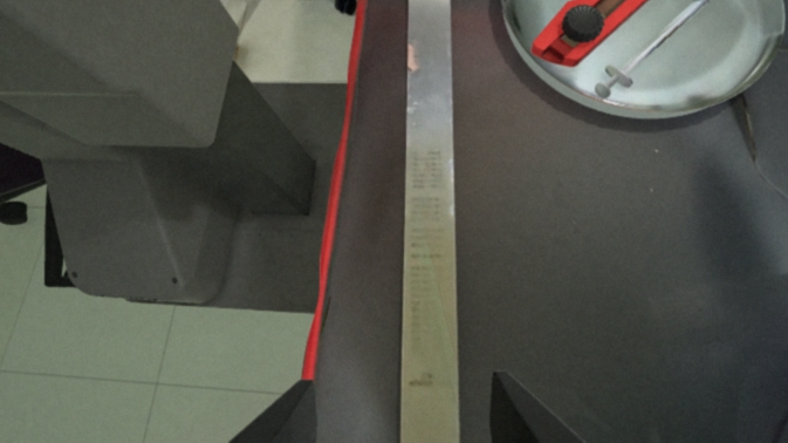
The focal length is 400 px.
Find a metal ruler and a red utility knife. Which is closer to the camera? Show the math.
Metal ruler: at (439, 326), depth ≈ 19.1 cm
Red utility knife: at (586, 27), depth ≈ 21.8 cm
Depths: 19.1 < 21.8
Closer to the camera: metal ruler
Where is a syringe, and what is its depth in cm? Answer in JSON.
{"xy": [623, 70], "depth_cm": 21.9}
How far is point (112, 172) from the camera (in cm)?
62.8
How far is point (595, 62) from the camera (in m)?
0.23
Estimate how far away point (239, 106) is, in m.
0.53
